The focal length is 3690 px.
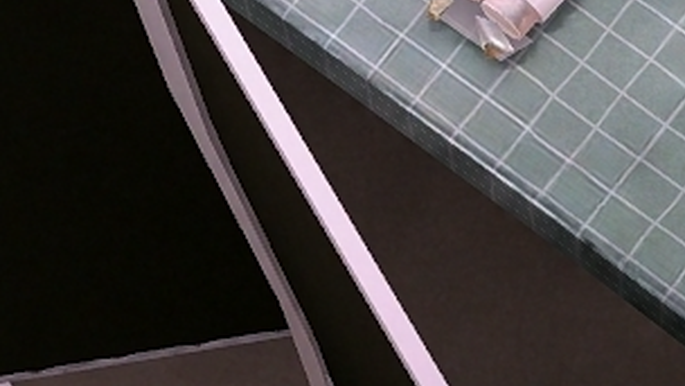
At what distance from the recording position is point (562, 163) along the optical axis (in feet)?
10.55

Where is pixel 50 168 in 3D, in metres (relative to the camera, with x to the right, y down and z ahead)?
(-0.240, -0.021, 3.051)

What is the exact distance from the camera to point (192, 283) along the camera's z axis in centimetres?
346.6

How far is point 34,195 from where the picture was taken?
312.3 centimetres

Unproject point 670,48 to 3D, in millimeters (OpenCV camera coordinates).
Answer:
(288, -127, 3237)

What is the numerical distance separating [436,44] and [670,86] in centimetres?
21.0

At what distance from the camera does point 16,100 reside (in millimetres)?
2862

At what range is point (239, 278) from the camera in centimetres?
346.9

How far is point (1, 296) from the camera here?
3.43 meters

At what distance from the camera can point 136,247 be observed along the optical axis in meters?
3.32

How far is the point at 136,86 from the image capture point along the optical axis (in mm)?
2842

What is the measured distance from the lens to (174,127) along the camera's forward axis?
295.3 cm

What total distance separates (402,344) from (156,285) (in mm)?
1343

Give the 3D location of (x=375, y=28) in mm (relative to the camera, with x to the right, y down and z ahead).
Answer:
(29, -145, 3262)

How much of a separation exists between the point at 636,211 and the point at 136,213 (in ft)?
1.42
